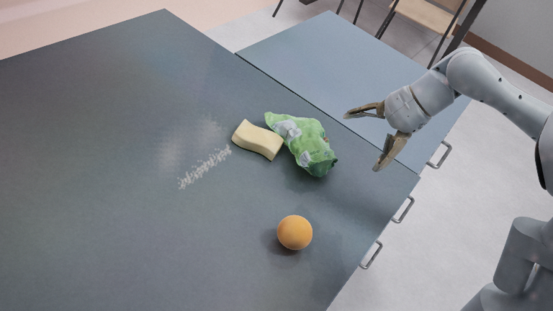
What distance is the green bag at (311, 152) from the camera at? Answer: About 1.3 meters
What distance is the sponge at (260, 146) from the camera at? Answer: About 1.3 meters
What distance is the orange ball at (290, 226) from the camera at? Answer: About 1.1 meters
